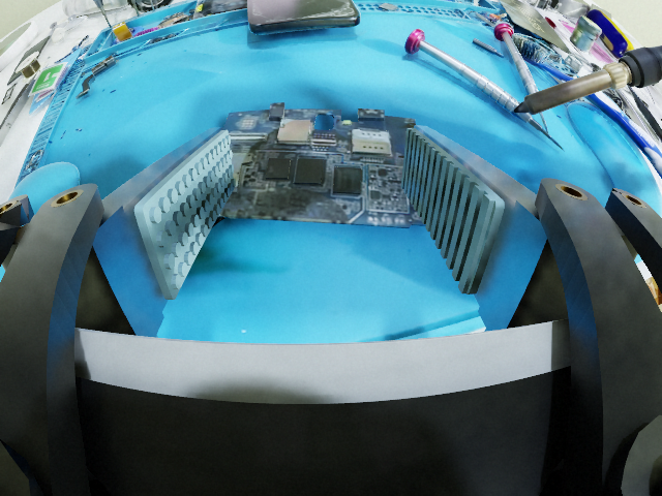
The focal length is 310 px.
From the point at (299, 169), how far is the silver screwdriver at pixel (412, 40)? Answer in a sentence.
The silver screwdriver at pixel (412, 40) lies at a distance from the point at (299, 169) of about 4.6 inches.

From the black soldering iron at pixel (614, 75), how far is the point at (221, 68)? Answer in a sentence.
The point at (221, 68) lies at a distance from the black soldering iron at pixel (614, 75) of about 8.1 inches.

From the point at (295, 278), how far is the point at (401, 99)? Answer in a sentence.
The point at (401, 99) lies at a distance from the point at (295, 278) of about 4.4 inches.

